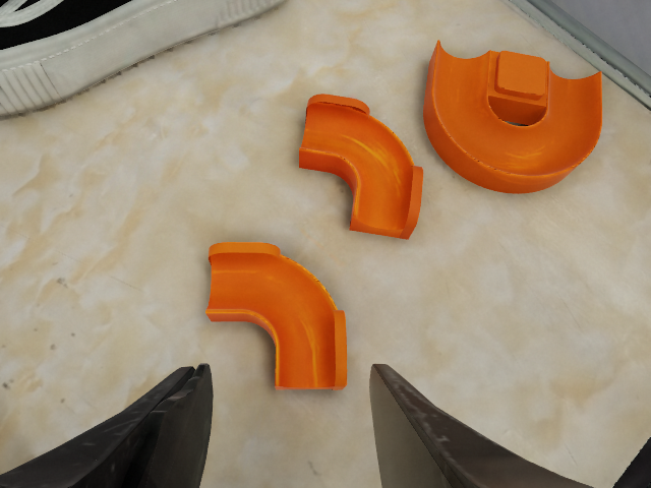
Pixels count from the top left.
Q: how far is it the point at column 342, row 103 to the orange curved toy at column 490, row 96
(Unit: centimeters) A rough figure will do. Number only.
A: 8
Q: Depth to the orange marble run bend at column 288, row 293, please. (Unit: centimeters) A rough figure will do. Number only.
A: 25
Q: Tell me the distance from the camera to the orange curved toy at column 490, row 96. (Unit: centimeters) A rough figure will do. Number only.
A: 28
Q: What's the distance to the point at column 326, row 300 from the camera position in centimeters? A rough figure will do. Number only.
A: 24
Q: How far from the camera would you say the point at column 342, row 103 is in centimeters? A rough figure will do. Number only.
A: 26
Q: What's the depth of the point at column 338, row 318 in this frame in centimeters? A rough figure will do. Number only.
A: 23
